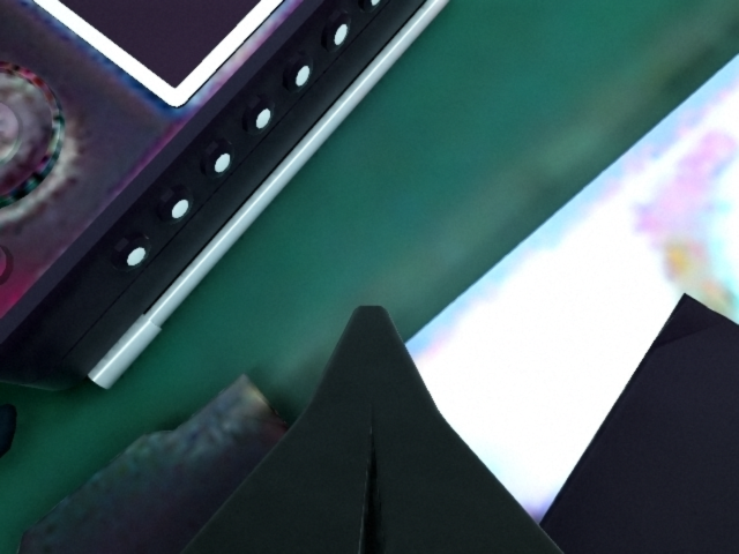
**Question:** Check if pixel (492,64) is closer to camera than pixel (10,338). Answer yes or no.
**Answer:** No.

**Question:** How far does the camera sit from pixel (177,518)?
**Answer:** About 11.0 centimetres.

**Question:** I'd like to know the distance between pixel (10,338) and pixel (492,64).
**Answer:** About 10.5 centimetres.

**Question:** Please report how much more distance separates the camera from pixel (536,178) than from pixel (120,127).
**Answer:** About 3.4 centimetres.

